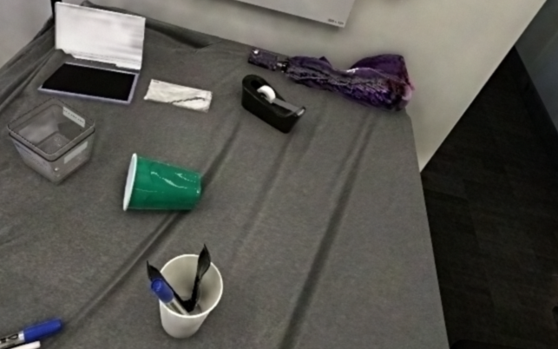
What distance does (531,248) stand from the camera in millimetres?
1988

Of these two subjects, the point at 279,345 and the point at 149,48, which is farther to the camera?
the point at 149,48

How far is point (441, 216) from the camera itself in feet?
6.49

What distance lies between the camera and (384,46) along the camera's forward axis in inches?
44.88

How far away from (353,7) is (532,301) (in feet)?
4.57

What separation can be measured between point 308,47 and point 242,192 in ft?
1.61

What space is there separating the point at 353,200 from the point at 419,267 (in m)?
0.17

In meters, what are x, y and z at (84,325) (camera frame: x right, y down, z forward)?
(-0.279, 0.215, 0.652)

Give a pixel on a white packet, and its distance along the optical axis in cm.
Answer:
[200,97], 99.0 cm

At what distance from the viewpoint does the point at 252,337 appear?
70.6 centimetres

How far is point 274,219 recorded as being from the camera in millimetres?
853

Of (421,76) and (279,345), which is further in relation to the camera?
(421,76)

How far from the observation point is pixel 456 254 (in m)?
1.87

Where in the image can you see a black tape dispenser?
[284, 122]

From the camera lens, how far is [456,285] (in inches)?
69.86

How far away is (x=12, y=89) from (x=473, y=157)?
6.761 ft

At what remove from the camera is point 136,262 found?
724mm

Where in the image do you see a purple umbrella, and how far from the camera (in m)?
(365,82), 1.083 m

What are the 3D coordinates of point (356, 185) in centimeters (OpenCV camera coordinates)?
(16.0, 2.1, 95.5)

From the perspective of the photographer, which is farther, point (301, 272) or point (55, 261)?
point (301, 272)
